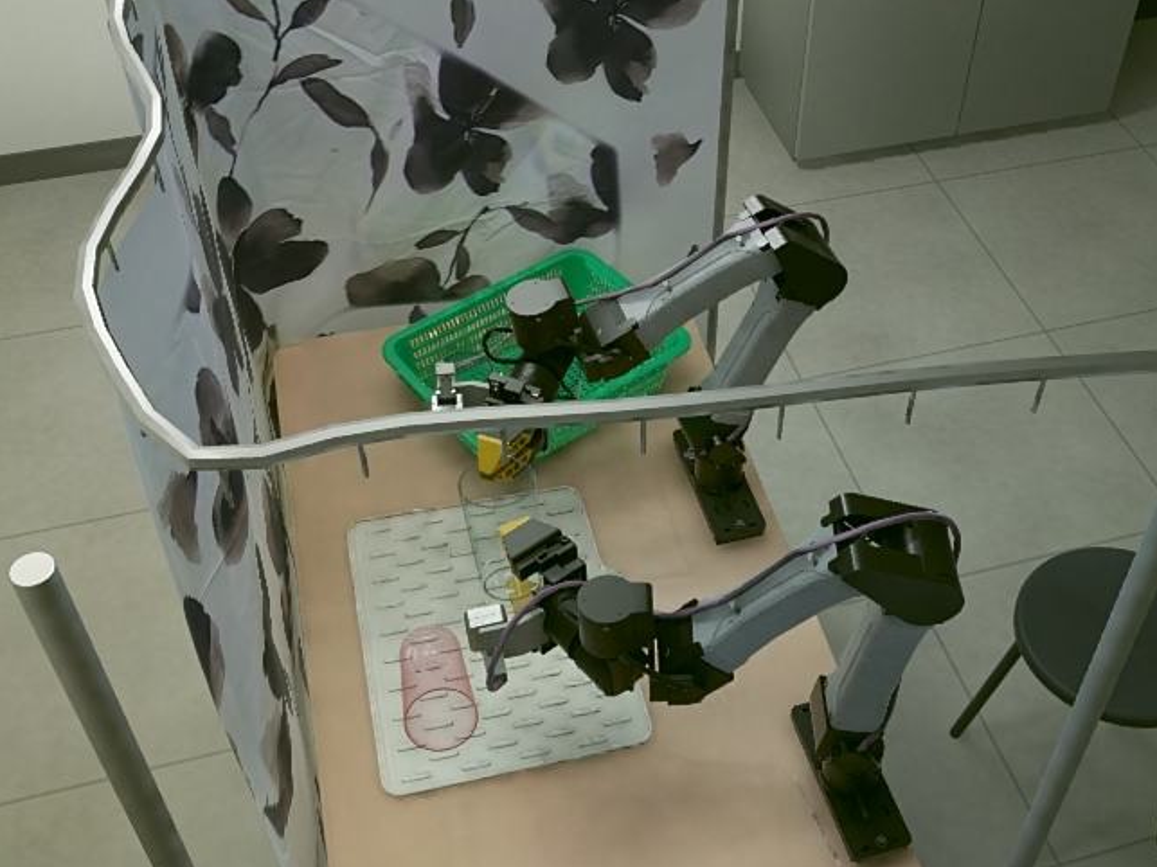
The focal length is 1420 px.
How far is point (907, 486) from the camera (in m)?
2.911
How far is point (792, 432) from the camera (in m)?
3.009
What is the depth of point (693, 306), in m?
1.608
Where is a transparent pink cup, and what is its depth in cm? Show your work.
Location: (443, 684)
Endpoints: (401, 690), (471, 686)
Size in the image = √((471 - 401)² + (690 - 686)²) = 70 px
True size ≈ 7.7 cm
Distance = focal length · true size / size in the image = 1420 · 7.7 / 70 = 156.2 cm
